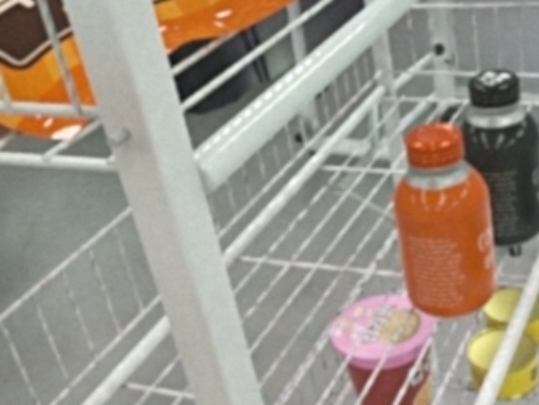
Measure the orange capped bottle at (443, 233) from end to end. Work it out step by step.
Real size ≈ 13.2 cm
Edges: (433, 123), (451, 318)
Apparent size = √((451 - 433)² + (318 - 123)²) = 196 px
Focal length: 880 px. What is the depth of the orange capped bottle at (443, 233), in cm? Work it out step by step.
Distance from the camera = focal length · real size / apparent size = 880 · 13.2 / 196 = 59.3 cm
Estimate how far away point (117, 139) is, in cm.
21.6
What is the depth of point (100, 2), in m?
0.203
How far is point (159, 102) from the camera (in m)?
0.220
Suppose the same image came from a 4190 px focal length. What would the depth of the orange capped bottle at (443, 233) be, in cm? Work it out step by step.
Distance from the camera = focal length · real size / apparent size = 4190 · 13.2 / 196 = 282.2 cm
